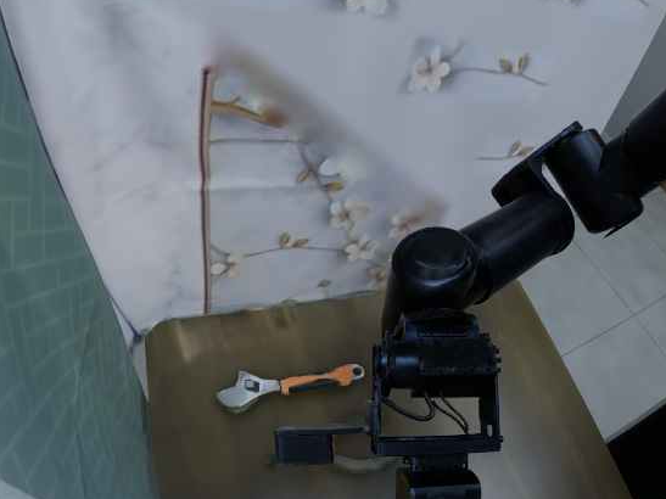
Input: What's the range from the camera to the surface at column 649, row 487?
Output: About 0.583 m
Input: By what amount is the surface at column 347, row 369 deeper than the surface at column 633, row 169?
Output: About 0.194 m
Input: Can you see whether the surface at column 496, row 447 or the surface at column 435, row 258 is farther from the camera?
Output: The surface at column 435, row 258
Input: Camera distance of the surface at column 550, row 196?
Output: About 0.480 m
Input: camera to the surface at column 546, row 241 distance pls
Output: About 0.459 m
